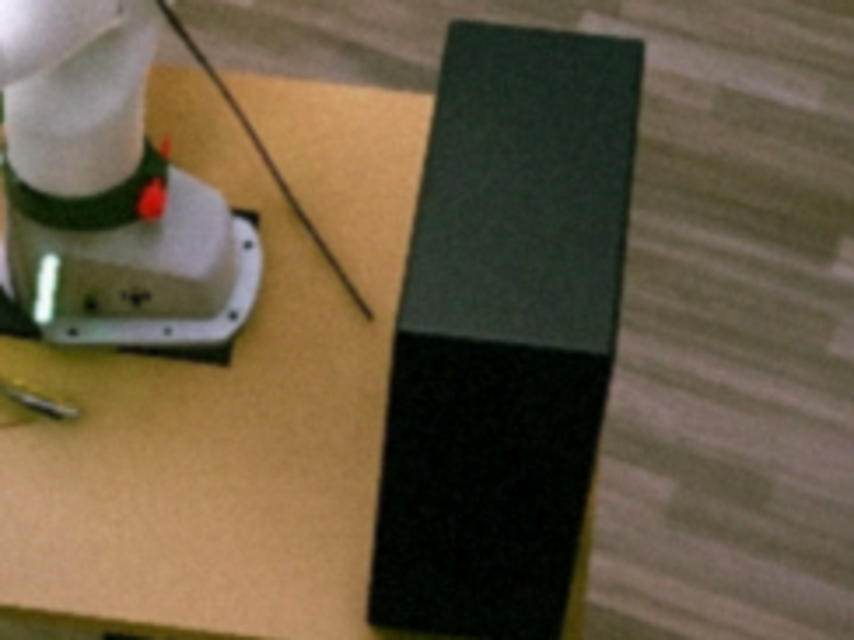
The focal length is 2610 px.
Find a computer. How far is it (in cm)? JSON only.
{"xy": [453, 421], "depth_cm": 175.7}
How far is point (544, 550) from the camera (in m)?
1.842
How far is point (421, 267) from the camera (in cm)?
174.1
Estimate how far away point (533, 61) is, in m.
1.887
